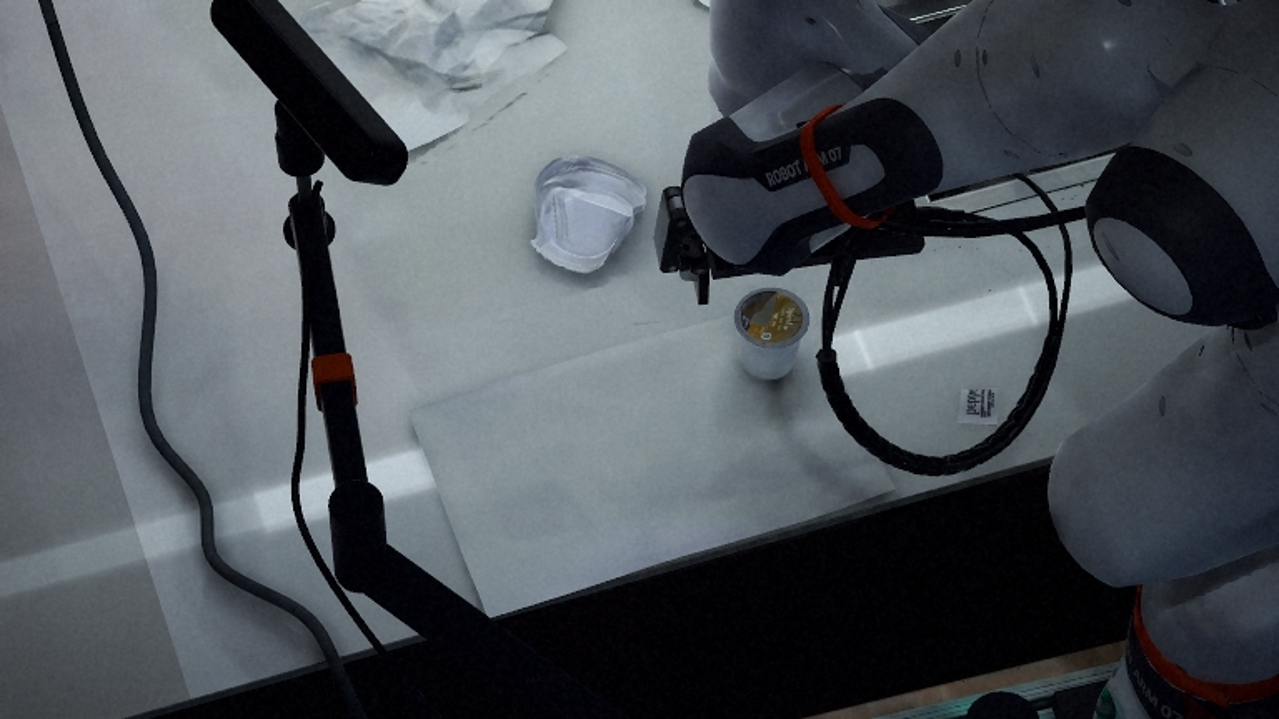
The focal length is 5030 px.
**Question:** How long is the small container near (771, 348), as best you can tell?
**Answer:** About 0.2 feet

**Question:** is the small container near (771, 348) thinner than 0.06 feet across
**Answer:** No

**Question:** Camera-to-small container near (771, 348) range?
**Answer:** About 10.8 feet

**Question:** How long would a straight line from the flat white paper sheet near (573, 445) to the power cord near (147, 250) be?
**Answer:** About 1.0 feet

